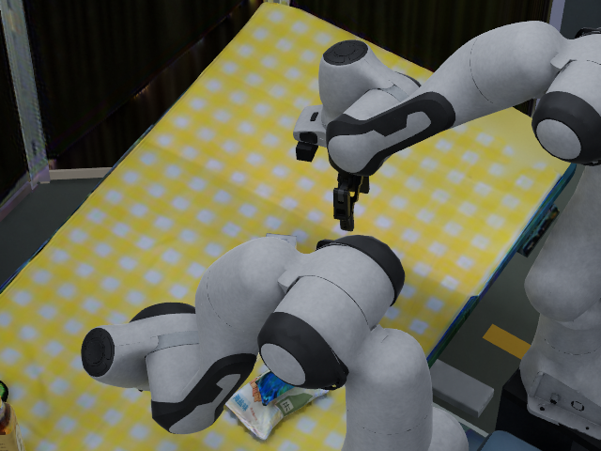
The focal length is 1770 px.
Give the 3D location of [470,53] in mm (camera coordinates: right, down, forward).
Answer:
(234, -238, 2440)

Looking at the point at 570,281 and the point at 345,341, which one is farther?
the point at 570,281

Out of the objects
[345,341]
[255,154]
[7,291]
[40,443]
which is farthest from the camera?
[255,154]

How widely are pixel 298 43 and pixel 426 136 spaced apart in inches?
35.53

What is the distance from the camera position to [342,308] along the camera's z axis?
2.119m

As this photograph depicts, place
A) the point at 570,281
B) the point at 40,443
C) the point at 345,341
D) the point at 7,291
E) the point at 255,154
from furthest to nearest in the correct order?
1. the point at 255,154
2. the point at 7,291
3. the point at 40,443
4. the point at 570,281
5. the point at 345,341

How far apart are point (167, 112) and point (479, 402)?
0.958m

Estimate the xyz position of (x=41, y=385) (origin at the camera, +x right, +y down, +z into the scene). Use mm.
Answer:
(-422, 261, 2882)

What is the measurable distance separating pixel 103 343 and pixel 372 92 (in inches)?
21.94

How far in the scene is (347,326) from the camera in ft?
6.956

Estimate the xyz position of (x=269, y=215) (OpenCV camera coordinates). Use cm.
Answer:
(-5.4, -1.7, 310.4)

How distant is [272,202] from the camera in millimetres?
3122

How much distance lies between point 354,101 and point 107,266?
1.970ft

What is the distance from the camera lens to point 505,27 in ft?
7.911

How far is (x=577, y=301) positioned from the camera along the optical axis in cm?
253.6

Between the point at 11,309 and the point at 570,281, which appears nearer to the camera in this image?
the point at 570,281

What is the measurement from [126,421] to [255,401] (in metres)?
0.212

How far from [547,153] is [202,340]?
43.05 inches

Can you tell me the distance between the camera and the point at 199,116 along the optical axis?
10.655 ft

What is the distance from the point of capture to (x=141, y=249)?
3056 mm

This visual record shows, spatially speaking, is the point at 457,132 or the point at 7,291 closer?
the point at 7,291

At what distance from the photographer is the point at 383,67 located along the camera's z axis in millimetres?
2659

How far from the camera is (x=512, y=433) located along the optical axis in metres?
2.965
